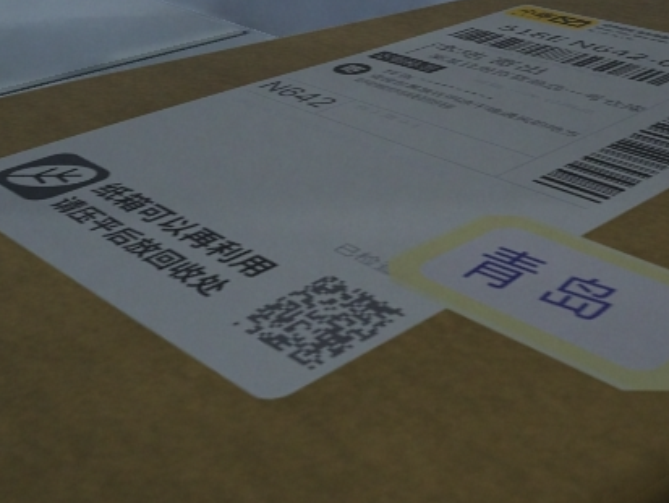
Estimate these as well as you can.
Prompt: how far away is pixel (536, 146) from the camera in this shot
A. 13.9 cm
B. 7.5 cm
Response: A. 13.9 cm

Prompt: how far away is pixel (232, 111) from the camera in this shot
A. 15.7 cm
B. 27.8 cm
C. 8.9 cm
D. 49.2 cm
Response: A. 15.7 cm

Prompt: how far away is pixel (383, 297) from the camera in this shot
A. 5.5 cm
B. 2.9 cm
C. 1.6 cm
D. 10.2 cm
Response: D. 10.2 cm

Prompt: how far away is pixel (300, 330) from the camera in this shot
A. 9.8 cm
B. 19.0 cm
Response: A. 9.8 cm

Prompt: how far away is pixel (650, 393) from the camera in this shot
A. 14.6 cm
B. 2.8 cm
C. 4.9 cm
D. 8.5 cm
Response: D. 8.5 cm

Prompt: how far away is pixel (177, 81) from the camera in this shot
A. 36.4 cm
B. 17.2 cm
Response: B. 17.2 cm

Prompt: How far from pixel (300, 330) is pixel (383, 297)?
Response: 1.0 cm

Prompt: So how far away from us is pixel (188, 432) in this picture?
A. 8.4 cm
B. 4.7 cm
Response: A. 8.4 cm

